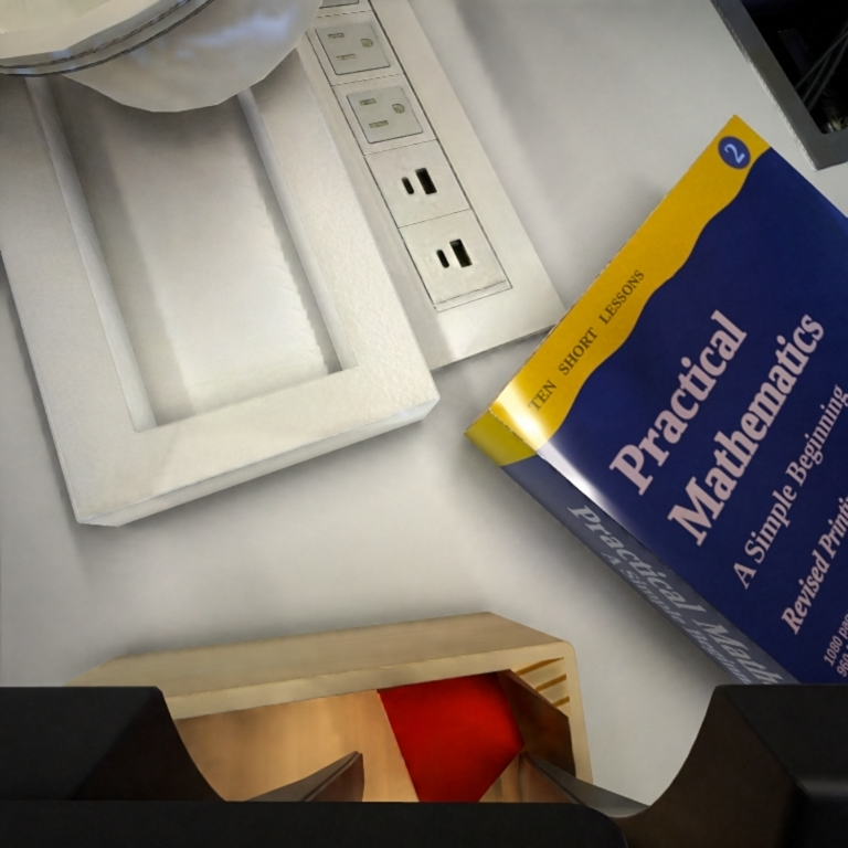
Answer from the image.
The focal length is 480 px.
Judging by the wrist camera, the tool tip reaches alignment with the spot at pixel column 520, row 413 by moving up.
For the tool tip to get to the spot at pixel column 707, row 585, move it 89mm to the right, 34mm up and 38mm forward.
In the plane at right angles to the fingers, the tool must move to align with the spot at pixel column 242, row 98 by 82mm to the left and 203mm up.
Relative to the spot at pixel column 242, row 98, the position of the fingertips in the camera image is lower.
